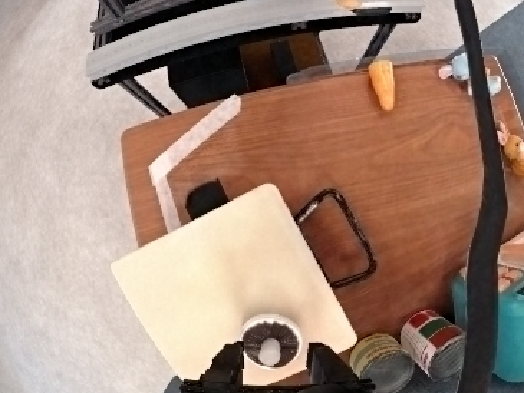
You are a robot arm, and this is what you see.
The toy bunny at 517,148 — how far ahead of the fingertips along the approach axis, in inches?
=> 4.3in forward.
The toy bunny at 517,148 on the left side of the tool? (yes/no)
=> no
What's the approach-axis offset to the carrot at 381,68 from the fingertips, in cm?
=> The carrot at 381,68: 10.8cm.
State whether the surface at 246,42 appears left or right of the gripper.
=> Confirmed: left.
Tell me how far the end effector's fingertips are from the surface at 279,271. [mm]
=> The surface at 279,271 is 61mm away.
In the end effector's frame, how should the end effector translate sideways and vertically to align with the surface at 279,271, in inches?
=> Go 0.1in to the right and 2.0in up.
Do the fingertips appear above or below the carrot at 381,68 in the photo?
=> In the photo, the fingertips are below the carrot at 381,68.
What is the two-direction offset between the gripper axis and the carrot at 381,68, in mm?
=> You'd move 123mm to the right and 255mm up.
